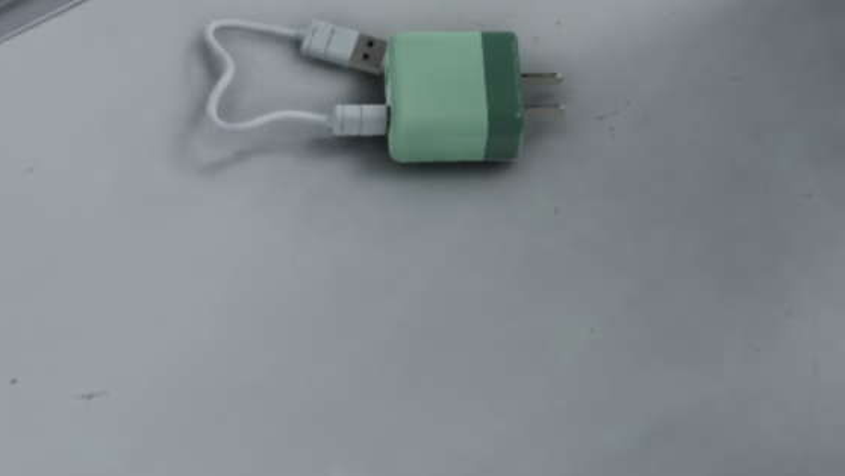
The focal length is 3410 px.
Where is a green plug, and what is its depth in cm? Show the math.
Location: (432, 106)
Edges: (474, 31), (476, 160)
Apparent span = √((476 - 474)² + (160 - 31)²) = 129 px
Physical span ≈ 4.5 cm
Depth = focal length · physical span / apparent span = 3410 · 4.5 / 129 = 119.0 cm
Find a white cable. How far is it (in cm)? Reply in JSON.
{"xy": [233, 25], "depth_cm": 121.8}
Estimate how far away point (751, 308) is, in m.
1.159
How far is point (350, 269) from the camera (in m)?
1.170
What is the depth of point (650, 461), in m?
1.131
